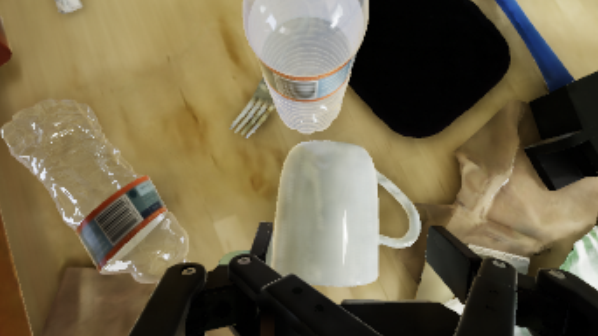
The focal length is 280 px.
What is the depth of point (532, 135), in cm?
28.0
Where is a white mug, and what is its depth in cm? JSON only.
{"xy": [308, 207], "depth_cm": 19.3}
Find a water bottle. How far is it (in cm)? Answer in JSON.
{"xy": [291, 20], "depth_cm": 11.4}
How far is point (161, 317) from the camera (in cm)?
7.6
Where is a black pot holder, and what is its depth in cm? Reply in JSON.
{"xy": [408, 48], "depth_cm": 28.7}
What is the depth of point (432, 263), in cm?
14.9
